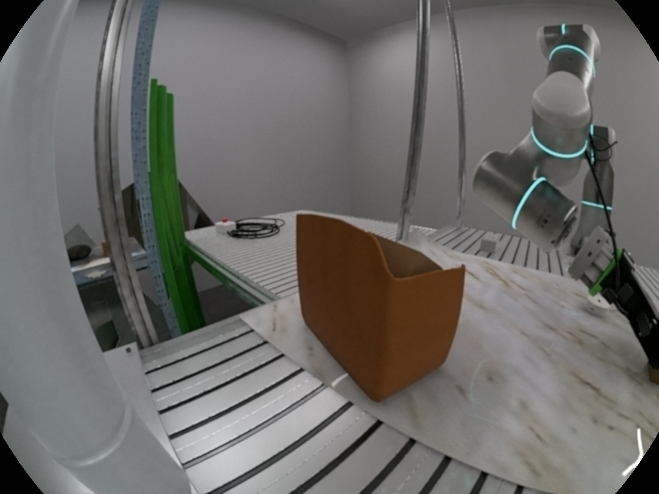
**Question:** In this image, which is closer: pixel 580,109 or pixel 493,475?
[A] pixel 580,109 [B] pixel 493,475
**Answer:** B

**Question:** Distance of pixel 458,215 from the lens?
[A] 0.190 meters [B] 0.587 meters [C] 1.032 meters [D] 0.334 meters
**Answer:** C

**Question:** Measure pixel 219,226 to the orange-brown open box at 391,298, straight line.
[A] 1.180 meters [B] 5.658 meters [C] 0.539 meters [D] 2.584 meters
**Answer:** A

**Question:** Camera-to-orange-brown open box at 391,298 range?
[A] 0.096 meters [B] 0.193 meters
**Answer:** B

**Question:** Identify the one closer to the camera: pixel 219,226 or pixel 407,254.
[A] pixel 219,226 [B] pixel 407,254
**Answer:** B

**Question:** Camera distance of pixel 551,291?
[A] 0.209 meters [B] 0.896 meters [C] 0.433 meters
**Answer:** C

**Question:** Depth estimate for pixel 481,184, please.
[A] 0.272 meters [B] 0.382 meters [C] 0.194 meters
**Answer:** B

